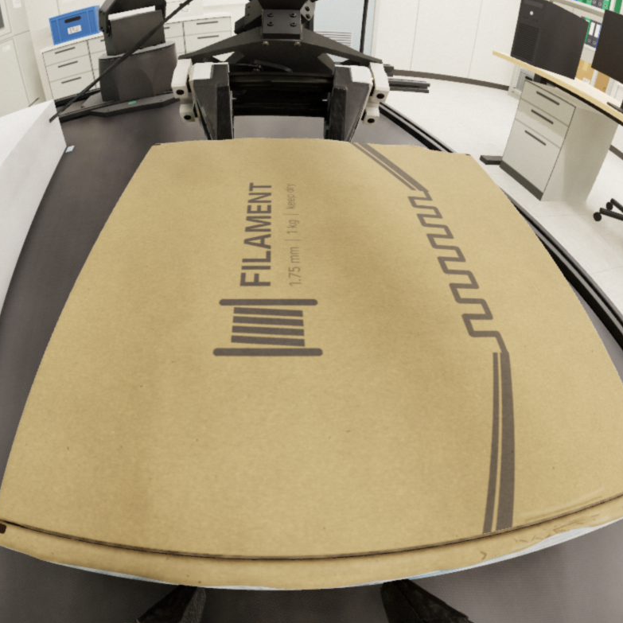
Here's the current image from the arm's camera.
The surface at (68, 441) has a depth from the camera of 8.0 cm.
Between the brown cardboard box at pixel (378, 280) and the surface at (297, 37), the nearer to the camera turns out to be the brown cardboard box at pixel (378, 280).
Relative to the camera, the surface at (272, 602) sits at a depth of 11.2 cm.
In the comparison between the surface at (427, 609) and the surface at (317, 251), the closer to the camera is the surface at (427, 609).
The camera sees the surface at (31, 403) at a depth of 8.5 cm.
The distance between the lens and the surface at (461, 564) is 7.0 cm.
